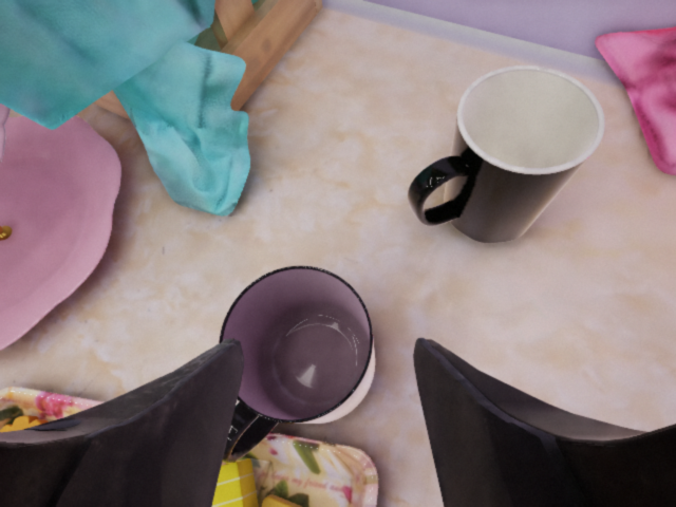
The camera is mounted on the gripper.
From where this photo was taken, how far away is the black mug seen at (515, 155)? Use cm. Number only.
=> 32.4
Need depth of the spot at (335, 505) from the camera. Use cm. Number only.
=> 26.1
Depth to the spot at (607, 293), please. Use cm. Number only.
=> 30.0
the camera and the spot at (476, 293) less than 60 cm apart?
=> yes
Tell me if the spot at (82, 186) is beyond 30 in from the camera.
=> no
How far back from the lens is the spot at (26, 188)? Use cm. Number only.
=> 40.4
